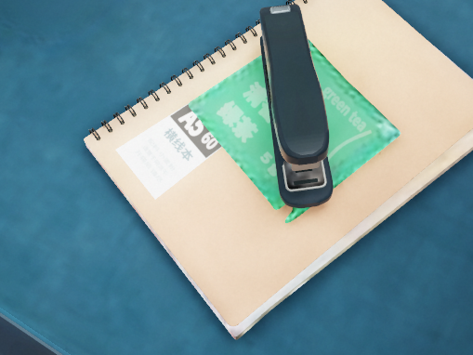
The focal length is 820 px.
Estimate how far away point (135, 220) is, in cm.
47.6
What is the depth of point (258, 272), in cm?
45.1
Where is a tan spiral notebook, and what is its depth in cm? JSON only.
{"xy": [156, 156], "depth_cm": 49.0}
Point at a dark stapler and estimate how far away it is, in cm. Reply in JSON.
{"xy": [293, 98], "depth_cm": 45.0}
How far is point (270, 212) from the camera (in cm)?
47.1
